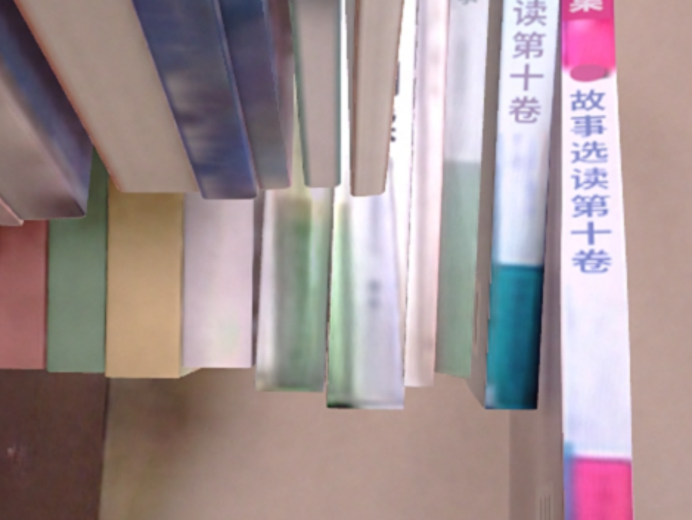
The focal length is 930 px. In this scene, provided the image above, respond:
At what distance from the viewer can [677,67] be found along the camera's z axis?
1053 millimetres

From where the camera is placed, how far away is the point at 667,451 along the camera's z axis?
3.047 ft

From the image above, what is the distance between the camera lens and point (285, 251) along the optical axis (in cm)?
27.5

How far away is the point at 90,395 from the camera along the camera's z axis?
0.885 m

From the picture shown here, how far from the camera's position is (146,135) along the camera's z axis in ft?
0.505

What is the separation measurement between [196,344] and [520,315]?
0.319ft

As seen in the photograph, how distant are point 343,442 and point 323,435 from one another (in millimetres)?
21

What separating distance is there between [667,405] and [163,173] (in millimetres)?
868

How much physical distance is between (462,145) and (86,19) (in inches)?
6.70

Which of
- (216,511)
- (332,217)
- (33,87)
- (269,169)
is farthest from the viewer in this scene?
(216,511)

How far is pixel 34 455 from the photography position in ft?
2.376

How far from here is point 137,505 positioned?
2.985 feet

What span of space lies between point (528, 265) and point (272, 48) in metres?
0.163

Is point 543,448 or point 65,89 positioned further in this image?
point 543,448

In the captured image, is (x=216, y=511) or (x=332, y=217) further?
(x=216, y=511)

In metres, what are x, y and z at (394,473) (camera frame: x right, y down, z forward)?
(0.048, 0.212, 0.921)

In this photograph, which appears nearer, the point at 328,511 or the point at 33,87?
the point at 33,87

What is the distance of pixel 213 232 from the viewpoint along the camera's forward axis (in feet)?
0.911

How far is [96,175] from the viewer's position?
27.7 centimetres

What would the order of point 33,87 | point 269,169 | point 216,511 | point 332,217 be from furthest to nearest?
point 216,511 > point 332,217 > point 269,169 > point 33,87

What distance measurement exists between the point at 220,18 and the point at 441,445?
84.3 cm

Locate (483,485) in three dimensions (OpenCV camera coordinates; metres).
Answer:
(0.136, 0.223, 0.918)

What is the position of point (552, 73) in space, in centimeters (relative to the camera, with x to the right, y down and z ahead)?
(6.1, -5.5, 27.7)
